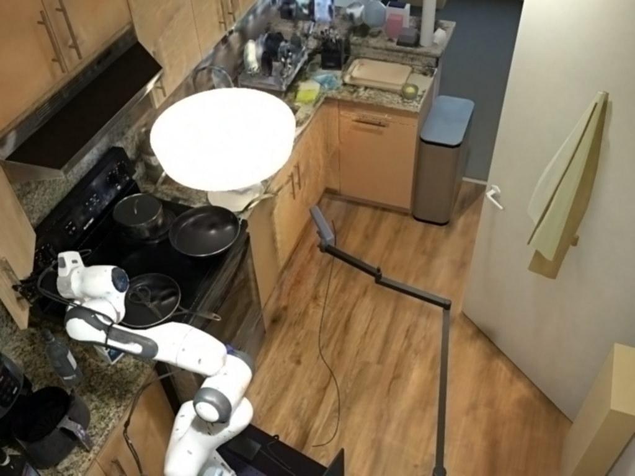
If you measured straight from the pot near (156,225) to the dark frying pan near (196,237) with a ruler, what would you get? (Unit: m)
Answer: 0.19 metres
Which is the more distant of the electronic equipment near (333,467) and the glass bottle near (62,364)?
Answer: The glass bottle
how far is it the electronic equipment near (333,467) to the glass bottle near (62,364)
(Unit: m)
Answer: 1.07 metres
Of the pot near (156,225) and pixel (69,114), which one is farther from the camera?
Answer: The pot near (156,225)
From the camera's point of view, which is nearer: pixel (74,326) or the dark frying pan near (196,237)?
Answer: Pixel (74,326)
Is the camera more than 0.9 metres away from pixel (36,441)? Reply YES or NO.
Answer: YES
